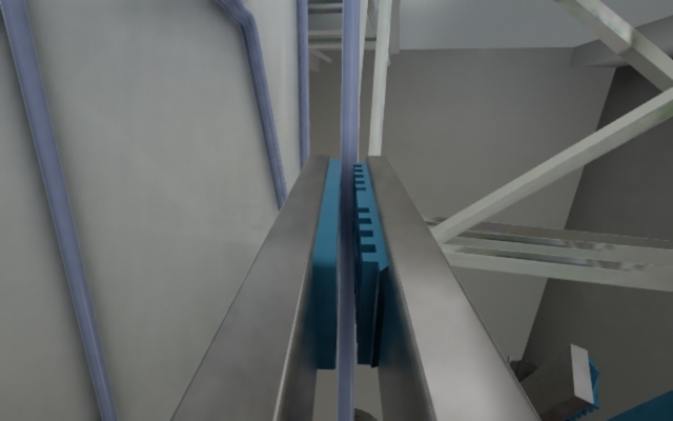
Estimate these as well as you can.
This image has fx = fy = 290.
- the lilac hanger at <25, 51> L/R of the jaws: left
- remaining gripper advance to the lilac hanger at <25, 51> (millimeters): 15
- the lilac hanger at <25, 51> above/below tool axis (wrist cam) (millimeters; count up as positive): 37
